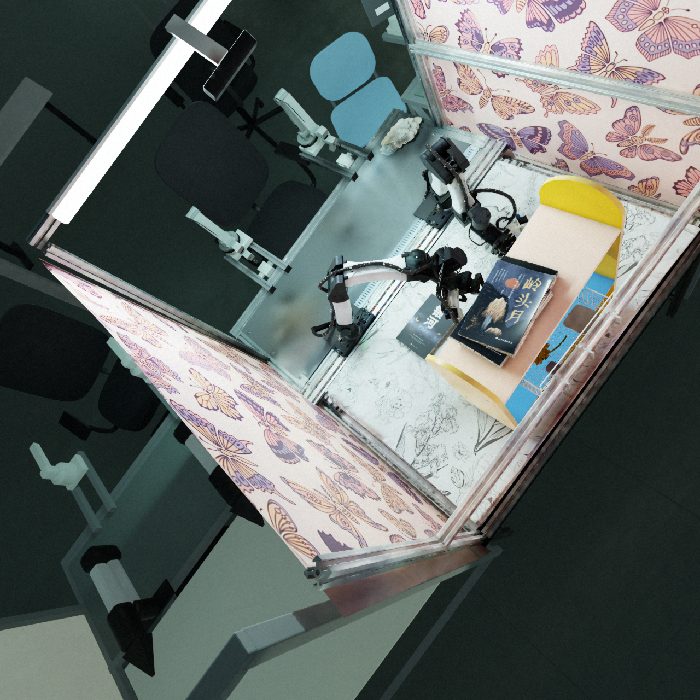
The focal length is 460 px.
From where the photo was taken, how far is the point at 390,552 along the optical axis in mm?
778

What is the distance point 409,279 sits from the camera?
1.33 meters

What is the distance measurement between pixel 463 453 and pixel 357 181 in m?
1.24

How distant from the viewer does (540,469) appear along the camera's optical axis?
139.9cm

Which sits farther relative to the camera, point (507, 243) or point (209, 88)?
point (507, 243)

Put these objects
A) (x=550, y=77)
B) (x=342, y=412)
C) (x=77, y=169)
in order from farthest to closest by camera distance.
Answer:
(x=342, y=412) > (x=550, y=77) > (x=77, y=169)

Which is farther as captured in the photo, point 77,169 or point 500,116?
point 500,116

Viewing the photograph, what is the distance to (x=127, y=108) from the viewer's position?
1098 millimetres

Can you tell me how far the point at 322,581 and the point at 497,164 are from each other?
1.63 m

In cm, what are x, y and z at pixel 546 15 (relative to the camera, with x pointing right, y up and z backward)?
(50.4, 86.0, -117.1)

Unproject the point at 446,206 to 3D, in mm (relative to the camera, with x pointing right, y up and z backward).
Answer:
(361, 535, -1707)

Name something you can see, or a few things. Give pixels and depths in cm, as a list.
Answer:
- dark blue book (513, 296): 106.8 cm

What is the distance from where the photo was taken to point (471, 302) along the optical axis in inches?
62.77

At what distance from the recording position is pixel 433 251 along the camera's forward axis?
172.4 cm

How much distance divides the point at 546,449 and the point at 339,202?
129.8 centimetres

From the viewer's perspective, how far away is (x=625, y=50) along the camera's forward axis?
111.1 cm

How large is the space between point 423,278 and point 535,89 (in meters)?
0.70

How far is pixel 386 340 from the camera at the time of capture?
169.1 centimetres
